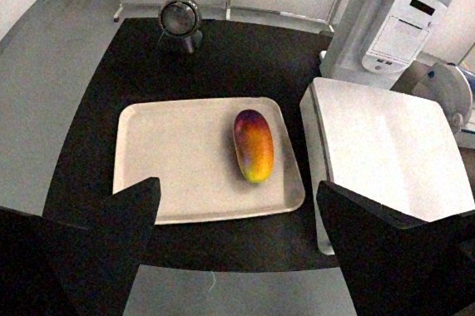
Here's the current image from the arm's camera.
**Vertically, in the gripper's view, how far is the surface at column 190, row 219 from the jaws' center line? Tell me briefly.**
The surface at column 190, row 219 is 16.7 cm down.

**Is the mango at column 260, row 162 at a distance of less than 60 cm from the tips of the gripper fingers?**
Yep

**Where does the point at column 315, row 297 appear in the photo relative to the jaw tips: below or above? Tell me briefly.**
In the photo, the point at column 315, row 297 is below the jaw tips.

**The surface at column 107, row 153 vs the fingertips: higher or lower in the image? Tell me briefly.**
The surface at column 107, row 153 is higher in the image.

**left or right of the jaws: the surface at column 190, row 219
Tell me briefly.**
The surface at column 190, row 219? left.

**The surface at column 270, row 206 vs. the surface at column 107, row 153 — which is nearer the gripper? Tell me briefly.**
Go with the surface at column 270, row 206.

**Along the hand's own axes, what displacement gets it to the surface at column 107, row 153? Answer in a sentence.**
Move the gripper 21.9 cm left, 9.5 cm down and 28.6 cm forward.

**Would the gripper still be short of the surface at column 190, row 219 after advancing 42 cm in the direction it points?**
Nope

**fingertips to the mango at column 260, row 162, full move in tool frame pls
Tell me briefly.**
It's 4.6 cm right, 9.0 cm down and 24.0 cm forward.

